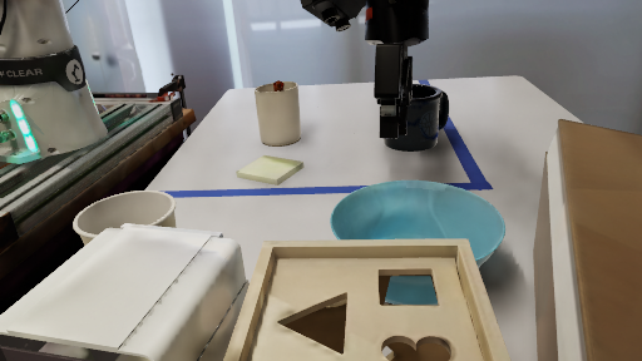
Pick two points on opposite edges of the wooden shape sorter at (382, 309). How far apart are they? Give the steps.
True size ≈ 12.0 cm
Opposite edges: (260, 309), (467, 309)
Size in the image = 467 - 260 = 207 px
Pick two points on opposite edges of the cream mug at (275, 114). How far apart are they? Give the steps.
True size ≈ 7.6 cm
Opposite edges: (257, 116), (299, 112)
Size in the image = √((299 - 257)² + (116 - 112)²) = 42 px
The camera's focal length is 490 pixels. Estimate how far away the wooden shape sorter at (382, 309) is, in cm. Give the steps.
Distance from the camera = focal length · true size / size in the image = 490 · 12.0 / 207 = 28.4 cm
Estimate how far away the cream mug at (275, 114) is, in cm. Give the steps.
Distance from the camera = focal length · true size / size in the image = 490 · 7.6 / 42 = 88.7 cm
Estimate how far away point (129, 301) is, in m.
0.29
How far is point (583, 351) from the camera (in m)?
0.22
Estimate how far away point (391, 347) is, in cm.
36.1
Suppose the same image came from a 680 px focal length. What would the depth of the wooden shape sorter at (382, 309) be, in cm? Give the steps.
Distance from the camera = focal length · true size / size in the image = 680 · 12.0 / 207 = 39.4 cm
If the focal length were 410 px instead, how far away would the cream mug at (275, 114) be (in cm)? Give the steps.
Distance from the camera = focal length · true size / size in the image = 410 · 7.6 / 42 = 74.2 cm
